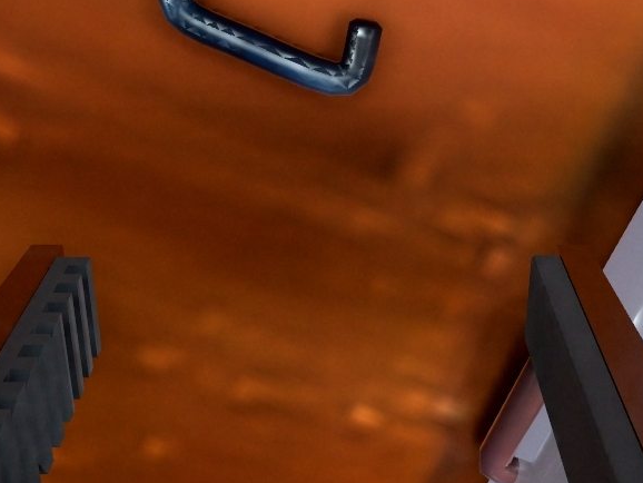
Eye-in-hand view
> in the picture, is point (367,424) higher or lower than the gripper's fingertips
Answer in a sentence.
In the picture, point (367,424) appears lower than the gripper's fingertips.
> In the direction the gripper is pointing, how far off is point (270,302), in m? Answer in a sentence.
Depth-wise, along the approach, point (270,302) lies in front of the fingers by 0.029 m.
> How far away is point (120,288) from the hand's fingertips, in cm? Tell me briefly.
Point (120,288) sits 4.5 cm from the gripper's fingertips.
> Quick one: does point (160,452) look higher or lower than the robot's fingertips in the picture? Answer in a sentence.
Point (160,452) is lower in the picture.
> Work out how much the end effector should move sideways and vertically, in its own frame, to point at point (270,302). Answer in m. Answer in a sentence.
The gripper should go 0.007 m to the left and 0.018 m down.
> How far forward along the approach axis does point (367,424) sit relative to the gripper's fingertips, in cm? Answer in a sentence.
The along-axis distance from the fingertips to point (367,424) works out to 2.9 cm.
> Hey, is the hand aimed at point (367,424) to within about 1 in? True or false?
False
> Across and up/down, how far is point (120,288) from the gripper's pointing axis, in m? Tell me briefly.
It's 0.030 m to the left and 0.016 m down.
